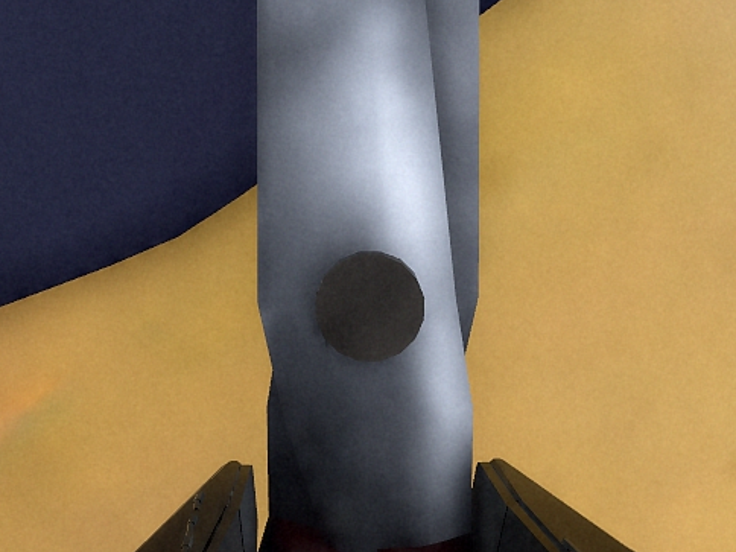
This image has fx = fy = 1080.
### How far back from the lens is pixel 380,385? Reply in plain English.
From where the picture was taken, pixel 380,385 is about 111 mm away.

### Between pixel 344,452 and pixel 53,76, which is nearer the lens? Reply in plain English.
Of pixel 53,76 and pixel 344,452, the camera is closer to pixel 344,452.

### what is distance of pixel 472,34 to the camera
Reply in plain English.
Pixel 472,34 sits 110 mm from the camera.

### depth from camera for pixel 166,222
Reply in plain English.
The z-distance from the camera to pixel 166,222 is 170 mm.

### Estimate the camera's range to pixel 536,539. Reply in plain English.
As far as I can tell, pixel 536,539 is 87 mm from the camera.

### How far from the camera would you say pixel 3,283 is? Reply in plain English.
The z-distance from the camera to pixel 3,283 is 172 mm.

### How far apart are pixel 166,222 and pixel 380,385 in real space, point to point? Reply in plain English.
The estimated distance from pixel 380,385 to pixel 166,222 is 70 mm.

